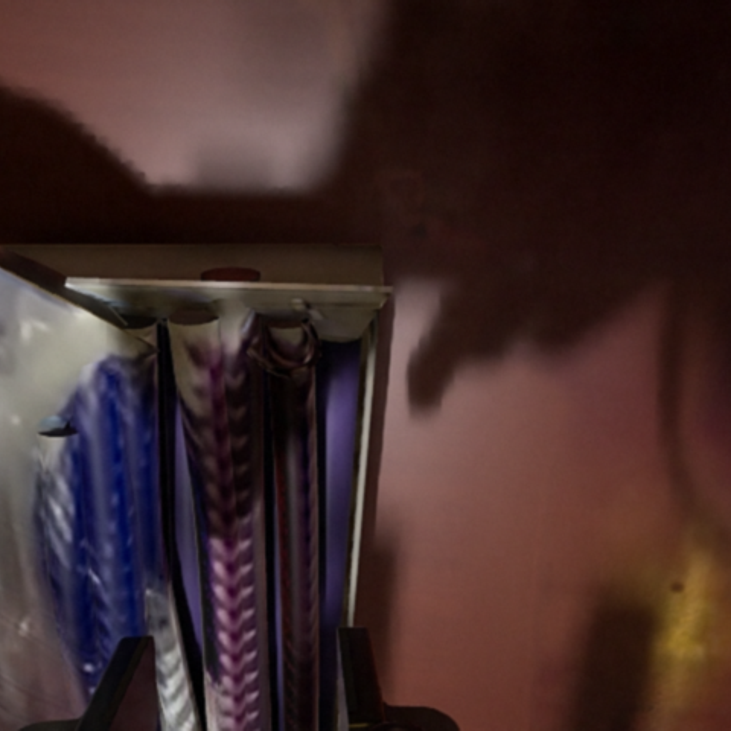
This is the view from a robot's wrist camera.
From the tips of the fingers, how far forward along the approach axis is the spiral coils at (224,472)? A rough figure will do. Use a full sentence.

Counting only the direction the gripper points, the spiral coils at (224,472) are ahead of the jaw tips by 4 centimetres.

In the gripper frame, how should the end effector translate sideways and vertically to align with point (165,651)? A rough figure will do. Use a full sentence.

The alignment correction needed for point (165,651) in the end effector's frame is 3 centimetres left and 3 centimetres down.

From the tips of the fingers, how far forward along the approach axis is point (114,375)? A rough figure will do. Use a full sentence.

Counting only the direction the gripper points, point (114,375) is ahead of the jaw tips by 3 centimetres.

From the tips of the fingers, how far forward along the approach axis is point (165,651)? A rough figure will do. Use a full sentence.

Counting only the direction the gripper points, point (165,651) is ahead of the jaw tips by 6 centimetres.

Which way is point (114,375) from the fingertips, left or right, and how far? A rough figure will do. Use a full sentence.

The off-center distance of point (114,375) from the gripper centerline is 4 centimetres left.

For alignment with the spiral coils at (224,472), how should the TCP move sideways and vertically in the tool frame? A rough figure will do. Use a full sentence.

Getting the TCP in line with the spiral coils at (224,472) takes 1 centimetre left and 4 centimetres up.

